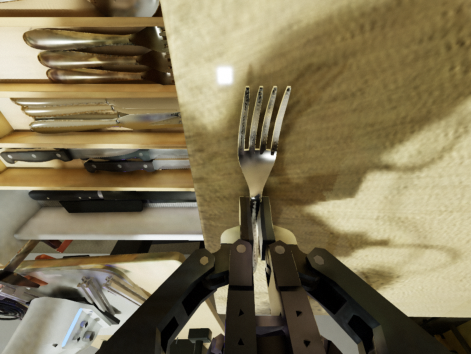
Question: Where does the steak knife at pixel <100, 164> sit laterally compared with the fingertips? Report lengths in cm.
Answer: 21.5 left

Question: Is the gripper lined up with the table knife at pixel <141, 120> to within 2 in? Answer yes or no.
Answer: no

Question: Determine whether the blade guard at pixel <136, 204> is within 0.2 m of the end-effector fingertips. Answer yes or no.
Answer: no

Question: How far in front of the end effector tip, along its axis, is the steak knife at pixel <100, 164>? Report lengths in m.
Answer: 0.145

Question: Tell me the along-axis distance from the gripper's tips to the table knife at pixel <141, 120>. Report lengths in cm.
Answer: 13.7

